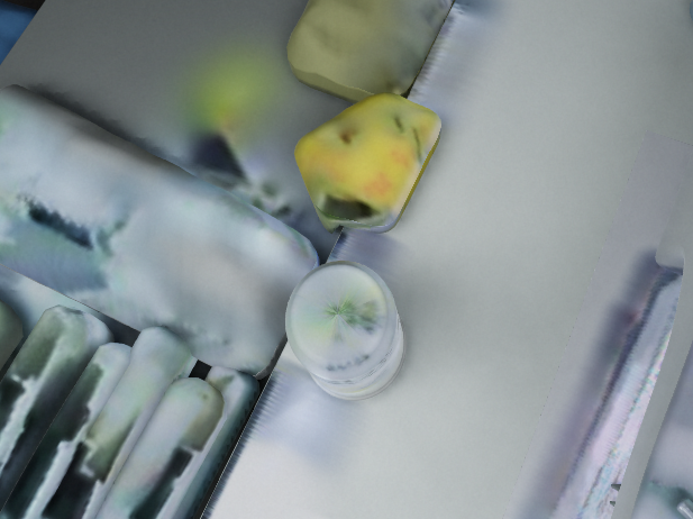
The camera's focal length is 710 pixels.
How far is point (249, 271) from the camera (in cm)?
68.5
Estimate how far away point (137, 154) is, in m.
0.772
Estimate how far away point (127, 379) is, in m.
0.651
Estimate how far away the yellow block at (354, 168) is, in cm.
73.8
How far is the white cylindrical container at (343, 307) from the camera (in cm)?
54.5
